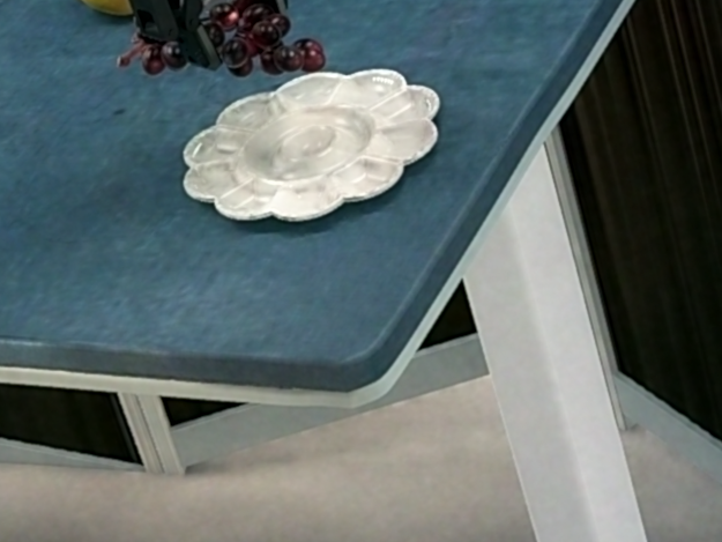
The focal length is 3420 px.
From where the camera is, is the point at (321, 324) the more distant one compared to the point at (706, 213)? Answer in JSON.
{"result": false}
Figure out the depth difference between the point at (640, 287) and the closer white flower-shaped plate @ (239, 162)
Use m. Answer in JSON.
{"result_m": 0.73}
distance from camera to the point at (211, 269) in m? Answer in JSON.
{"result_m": 2.21}
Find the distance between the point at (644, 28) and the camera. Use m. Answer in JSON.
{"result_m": 2.76}
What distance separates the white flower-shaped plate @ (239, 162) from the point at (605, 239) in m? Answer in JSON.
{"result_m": 0.80}
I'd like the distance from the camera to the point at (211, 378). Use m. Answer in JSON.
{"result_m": 2.14}
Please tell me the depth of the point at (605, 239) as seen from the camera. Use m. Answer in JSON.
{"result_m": 3.03}
